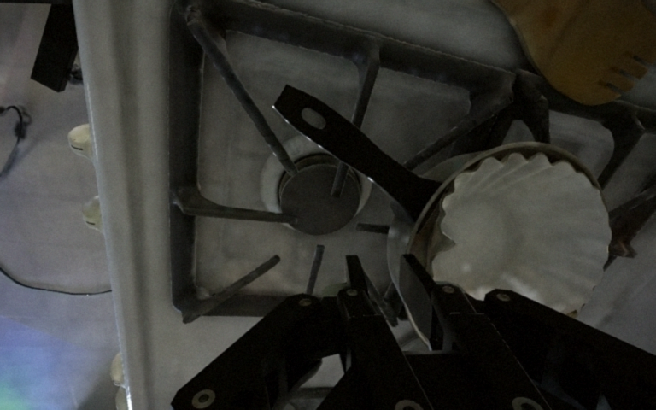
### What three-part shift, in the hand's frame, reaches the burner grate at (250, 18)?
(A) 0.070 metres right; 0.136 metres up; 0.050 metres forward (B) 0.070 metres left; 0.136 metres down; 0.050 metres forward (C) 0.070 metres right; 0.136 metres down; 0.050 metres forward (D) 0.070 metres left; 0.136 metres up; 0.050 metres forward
D

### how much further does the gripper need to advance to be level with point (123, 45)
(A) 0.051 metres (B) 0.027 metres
A

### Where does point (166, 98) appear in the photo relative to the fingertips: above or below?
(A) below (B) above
B

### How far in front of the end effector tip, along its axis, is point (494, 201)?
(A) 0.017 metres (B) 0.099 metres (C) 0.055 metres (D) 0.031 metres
B

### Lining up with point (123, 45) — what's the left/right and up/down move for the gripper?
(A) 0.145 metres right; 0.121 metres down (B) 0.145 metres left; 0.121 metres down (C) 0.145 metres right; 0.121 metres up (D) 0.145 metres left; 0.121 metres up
D

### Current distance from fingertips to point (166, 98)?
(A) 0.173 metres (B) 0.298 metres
A

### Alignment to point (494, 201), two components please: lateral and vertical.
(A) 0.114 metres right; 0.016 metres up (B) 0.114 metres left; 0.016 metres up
A

